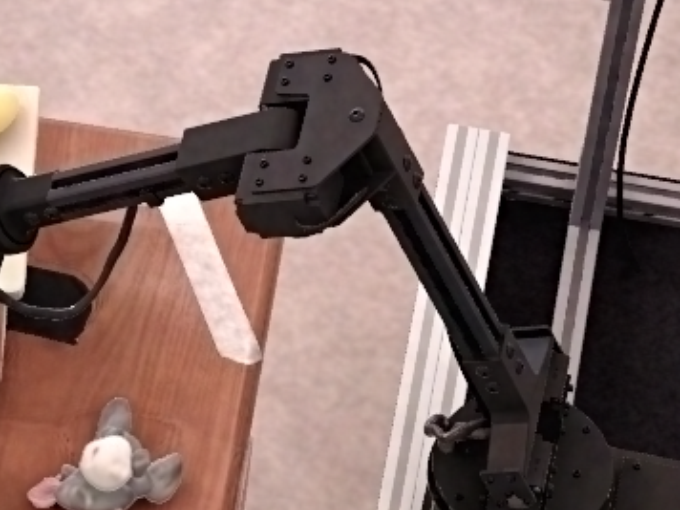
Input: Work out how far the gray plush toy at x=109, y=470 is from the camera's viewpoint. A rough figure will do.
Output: 2.9 metres
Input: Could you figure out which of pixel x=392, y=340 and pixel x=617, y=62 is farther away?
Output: Pixel x=392, y=340
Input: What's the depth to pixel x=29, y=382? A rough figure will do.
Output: 3.0 metres
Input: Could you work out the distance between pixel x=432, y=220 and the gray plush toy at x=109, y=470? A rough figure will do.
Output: 0.3 metres
